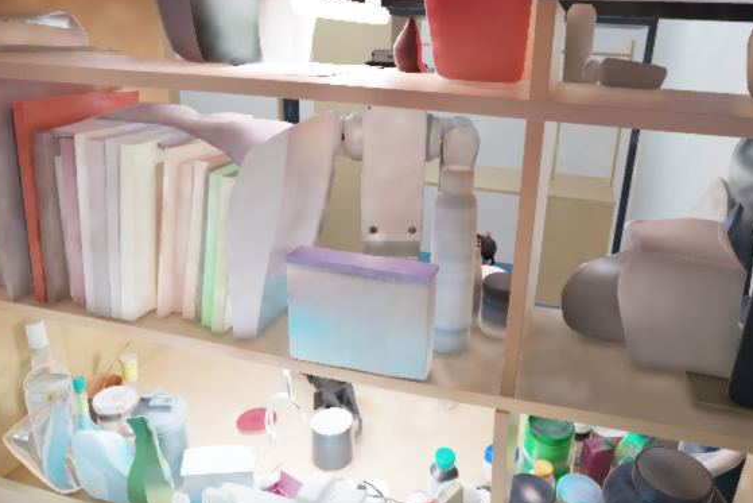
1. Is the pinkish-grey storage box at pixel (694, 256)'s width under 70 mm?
No.
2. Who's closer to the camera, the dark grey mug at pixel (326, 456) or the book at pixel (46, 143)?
book
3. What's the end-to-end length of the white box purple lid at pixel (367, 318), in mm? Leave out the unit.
198
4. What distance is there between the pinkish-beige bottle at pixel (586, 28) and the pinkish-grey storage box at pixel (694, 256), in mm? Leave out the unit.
339
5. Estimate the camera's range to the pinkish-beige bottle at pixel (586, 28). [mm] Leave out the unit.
752
